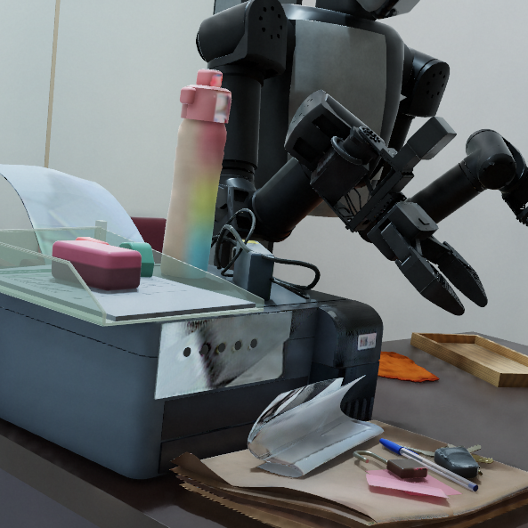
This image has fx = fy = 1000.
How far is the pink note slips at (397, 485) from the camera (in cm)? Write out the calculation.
True size: about 8.2 cm
Edge pixels: (366, 479), (446, 495)
Apparent size = sqrt((446 - 366)^2 + (495 - 479)^2) = 82 px
Distance = focal length * true size / apparent size = 1000 * 8.2 / 82 = 100.0 cm
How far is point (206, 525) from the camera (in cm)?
97.9
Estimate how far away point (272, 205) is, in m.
1.430
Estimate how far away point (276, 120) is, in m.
1.688
